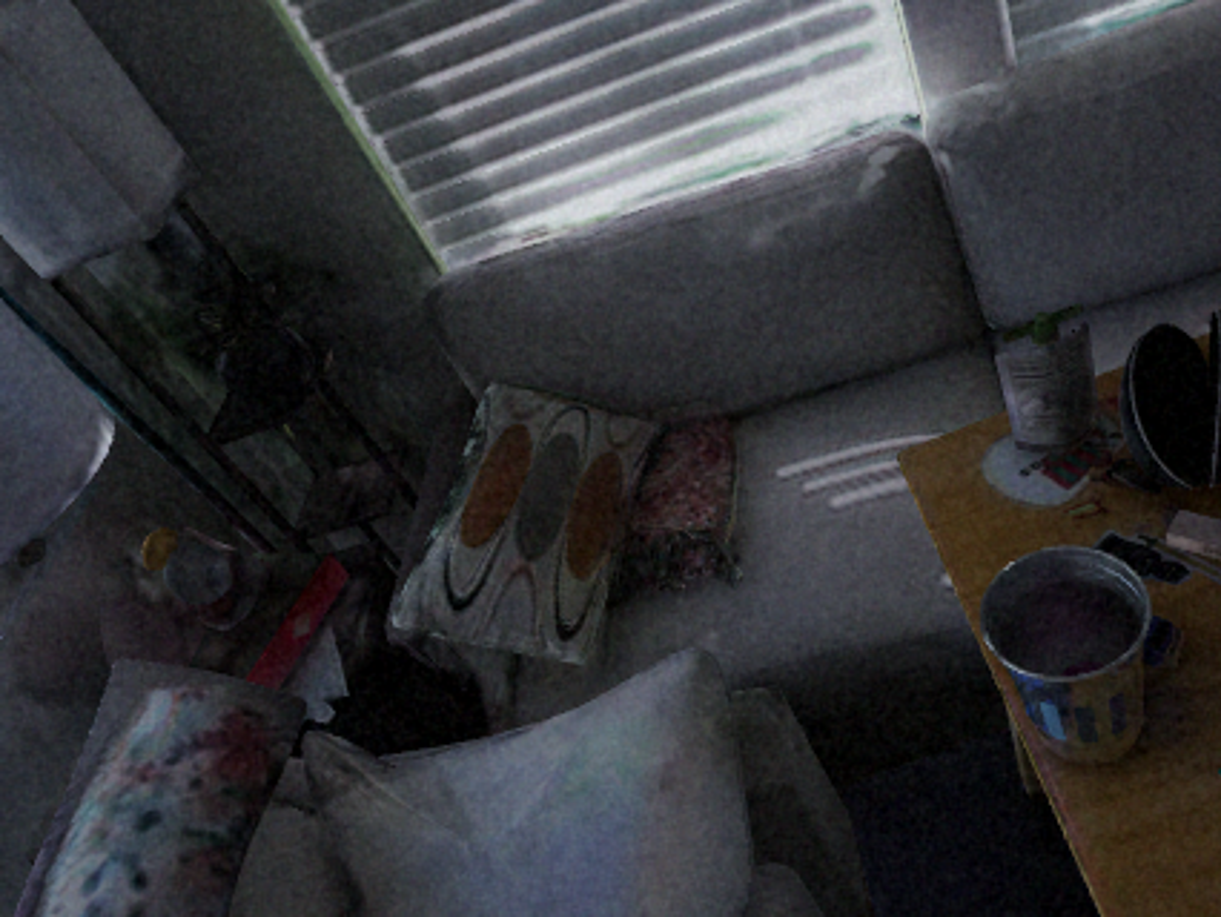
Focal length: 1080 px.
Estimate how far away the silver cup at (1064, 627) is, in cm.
69.7
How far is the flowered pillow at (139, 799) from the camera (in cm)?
131.3
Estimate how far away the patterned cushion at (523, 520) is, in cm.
167.5
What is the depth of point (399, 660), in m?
1.816
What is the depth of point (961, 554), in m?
0.845
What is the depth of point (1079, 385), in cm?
84.8
